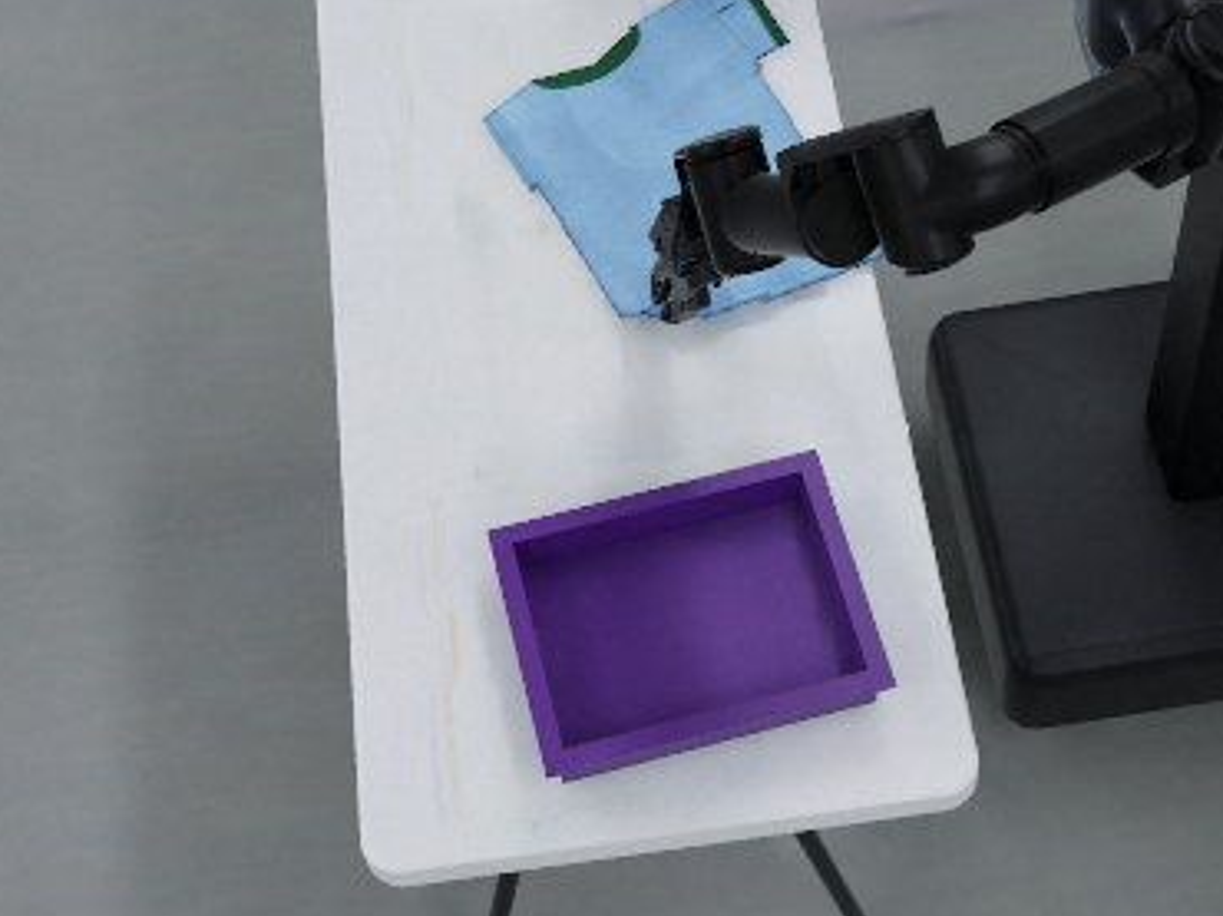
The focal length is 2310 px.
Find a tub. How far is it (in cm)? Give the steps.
Pixel: (639, 629)
Opposite edges: (519, 658), (858, 573)
Apparent span = √((858 - 519)² + (658 - 573)²) = 349 px
Real span ≈ 34.2 cm
Distance from the camera = focal length · real span / apparent span = 2310 · 34.2 / 349 = 226.4 cm
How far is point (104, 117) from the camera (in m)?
3.715
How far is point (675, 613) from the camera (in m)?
2.323
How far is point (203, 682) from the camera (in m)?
3.142
